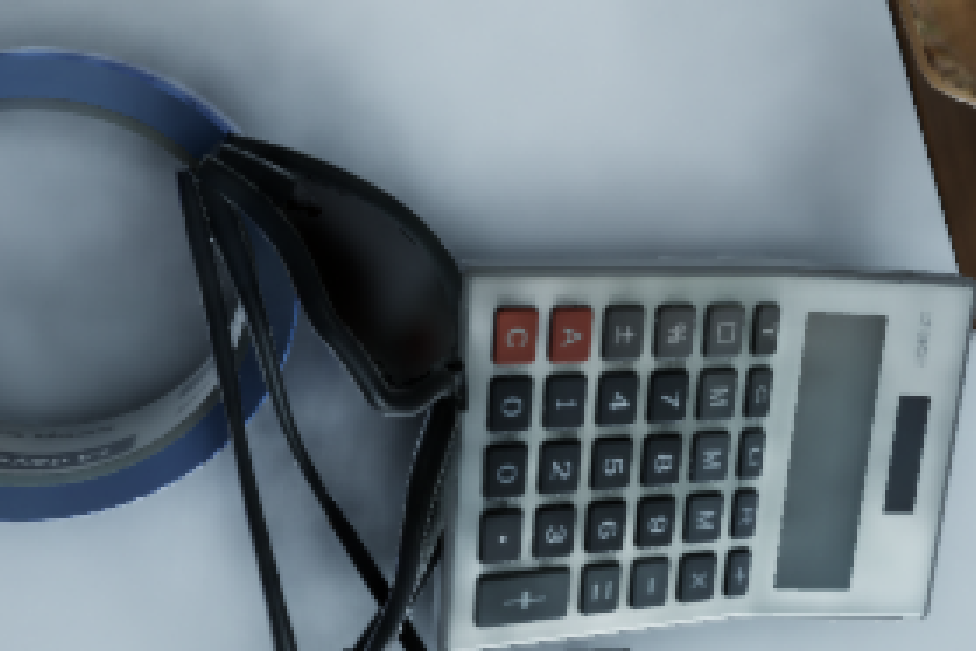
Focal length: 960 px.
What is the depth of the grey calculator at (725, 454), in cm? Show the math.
Real size ~ 14.0 cm
Edge pixels: (458, 458), (954, 451)
Size in the image = sqrt((954 - 458)**2 + (458 - 451)**2) = 496 px
Depth = focal length * real size / size in the image = 960 * 14.0 / 496 = 27.1 cm
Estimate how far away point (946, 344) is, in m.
0.265
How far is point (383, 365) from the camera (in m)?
0.197
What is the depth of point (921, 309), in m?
0.262
